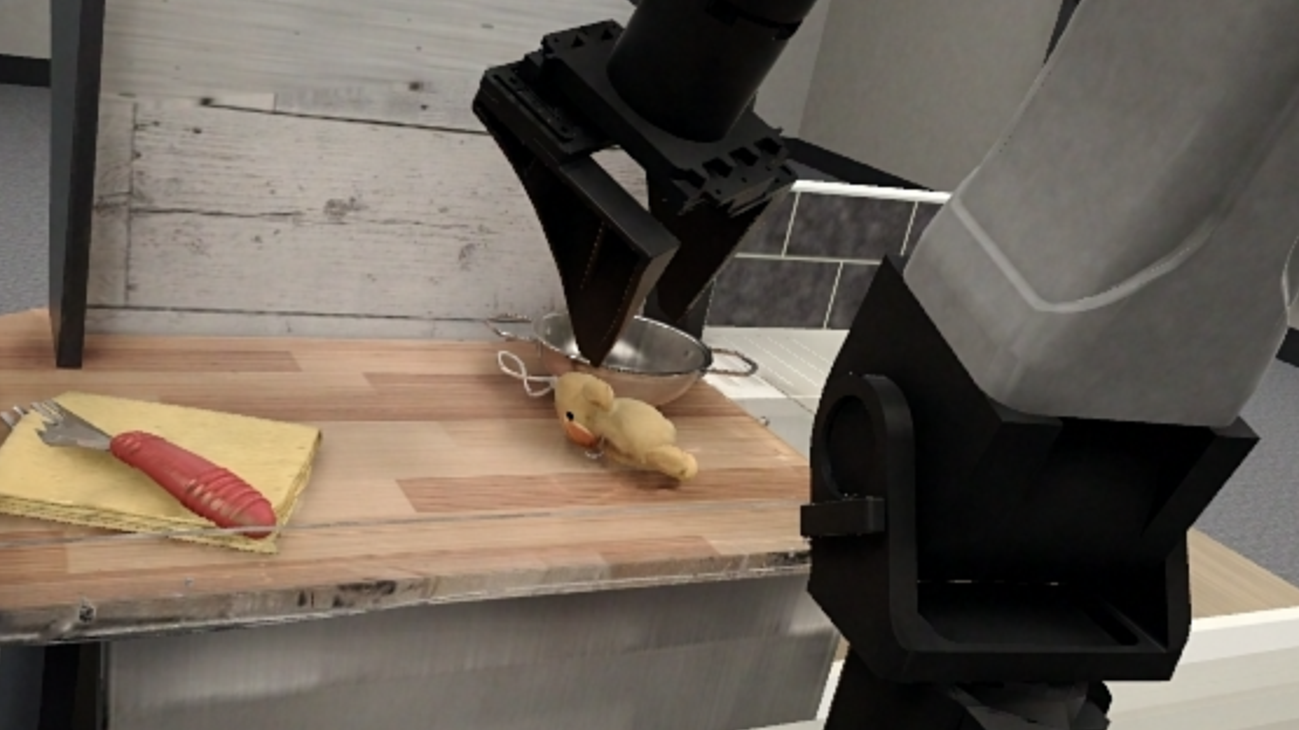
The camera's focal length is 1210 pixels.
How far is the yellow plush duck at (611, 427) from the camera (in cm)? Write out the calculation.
Actual size ≈ 10.7 cm
Edge pixels: (500, 369), (697, 472)
Apparent size = √((697 − 500)² + (472 − 369)²) = 222 px
Depth = focal length × actual size / apparent size = 1210 × 10.7 / 222 = 58.3 cm
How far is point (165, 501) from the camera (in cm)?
45.7
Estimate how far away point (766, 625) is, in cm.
56.0
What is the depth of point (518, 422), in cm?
59.9
